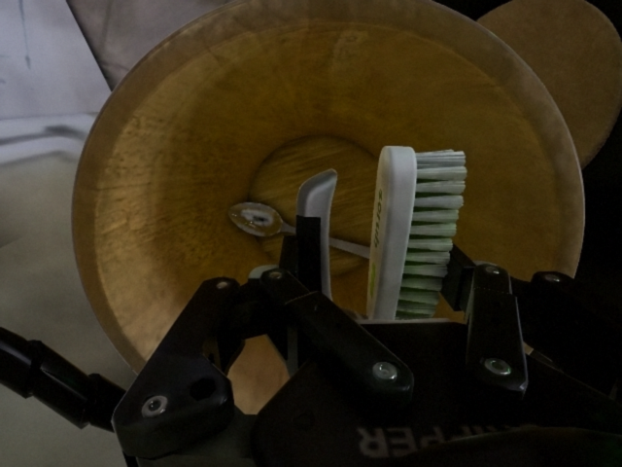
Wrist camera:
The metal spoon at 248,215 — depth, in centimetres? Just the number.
32
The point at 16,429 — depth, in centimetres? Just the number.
23
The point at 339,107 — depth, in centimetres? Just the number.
26
